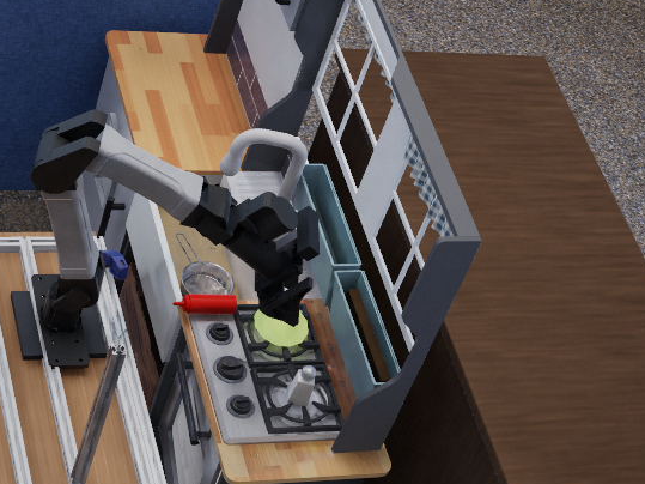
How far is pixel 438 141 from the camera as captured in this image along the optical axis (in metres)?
2.844

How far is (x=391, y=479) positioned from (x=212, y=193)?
79.6cm

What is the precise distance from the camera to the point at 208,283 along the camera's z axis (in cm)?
328.9

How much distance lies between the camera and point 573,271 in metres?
3.297

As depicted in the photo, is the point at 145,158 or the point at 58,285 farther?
the point at 58,285

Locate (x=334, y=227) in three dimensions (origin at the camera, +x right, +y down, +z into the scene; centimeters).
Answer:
(2.1, -2.7, 322.8)

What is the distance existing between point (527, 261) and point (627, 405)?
33.9 cm

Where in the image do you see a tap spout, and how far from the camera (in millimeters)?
[233,162], 3209 millimeters

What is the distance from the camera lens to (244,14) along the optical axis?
357.5 cm

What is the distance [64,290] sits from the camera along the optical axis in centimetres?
295.1

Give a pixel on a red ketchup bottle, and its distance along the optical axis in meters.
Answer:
[204,302], 3.132 meters

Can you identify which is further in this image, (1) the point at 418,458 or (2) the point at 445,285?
(1) the point at 418,458

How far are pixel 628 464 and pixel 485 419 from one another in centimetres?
25.3

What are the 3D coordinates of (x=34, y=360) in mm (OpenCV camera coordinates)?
(-475, 194, 2999)

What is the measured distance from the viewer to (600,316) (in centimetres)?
323.3

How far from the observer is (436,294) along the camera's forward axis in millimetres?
2783

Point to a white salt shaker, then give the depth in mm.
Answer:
[300, 385], 3030 mm

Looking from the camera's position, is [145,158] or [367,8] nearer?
[145,158]

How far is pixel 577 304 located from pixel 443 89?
0.566 m

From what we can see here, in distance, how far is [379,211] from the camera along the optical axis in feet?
10.007
